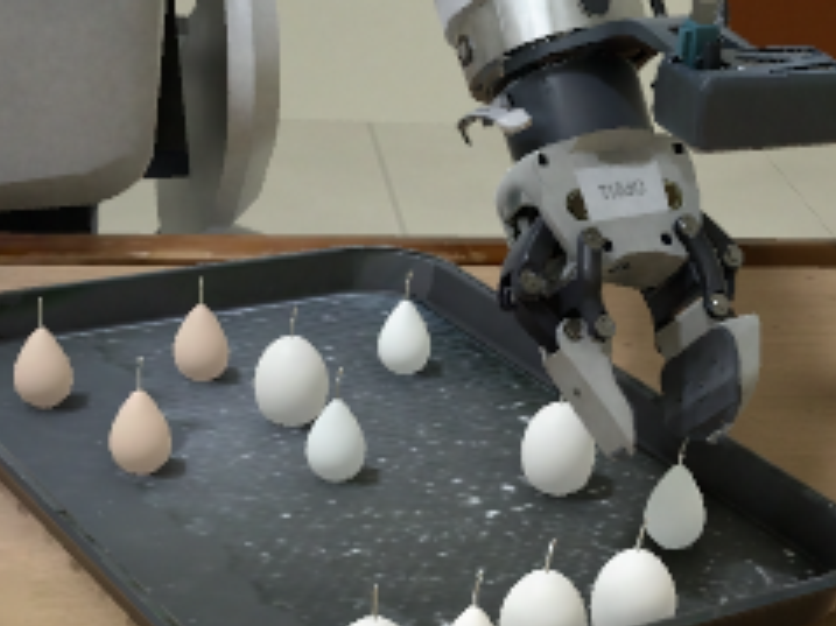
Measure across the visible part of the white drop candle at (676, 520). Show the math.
Physical span ≈ 2.8 cm
Opposite edges: (658, 482), (688, 543)
Span in pixels = sqrt((688 - 658)^2 + (543 - 482)^2) = 68 px
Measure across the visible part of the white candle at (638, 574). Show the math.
Physical span ≈ 2.7 cm
Opposite edges: (595, 589), (663, 566)
Span in pixels = sqrt((663 - 595)^2 + (589 - 566)^2) = 72 px
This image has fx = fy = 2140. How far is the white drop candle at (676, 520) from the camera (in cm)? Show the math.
Depth = focal length * physical span / span in pixels = 2140 * 2.8 / 68 = 88.1 cm
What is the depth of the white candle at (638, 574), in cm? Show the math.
Depth = focal length * physical span / span in pixels = 2140 * 2.7 / 72 = 80.2 cm
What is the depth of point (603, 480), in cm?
93.7
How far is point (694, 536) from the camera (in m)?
0.88
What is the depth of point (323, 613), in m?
0.81
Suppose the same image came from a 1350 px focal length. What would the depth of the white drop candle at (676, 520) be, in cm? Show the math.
Depth = focal length * physical span / span in pixels = 1350 * 2.8 / 68 = 55.6 cm
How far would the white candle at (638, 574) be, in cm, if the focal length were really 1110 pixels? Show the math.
Depth = focal length * physical span / span in pixels = 1110 * 2.7 / 72 = 41.6 cm
